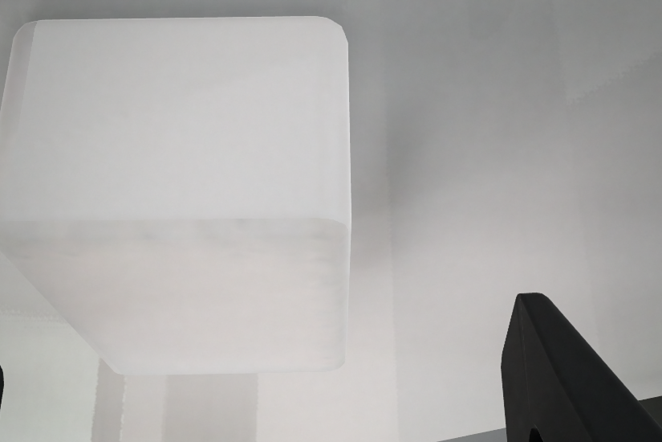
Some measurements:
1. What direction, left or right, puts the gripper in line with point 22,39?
That's left.
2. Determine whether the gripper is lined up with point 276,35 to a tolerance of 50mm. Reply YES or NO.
YES.
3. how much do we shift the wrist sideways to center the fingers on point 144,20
Looks like 8mm left.
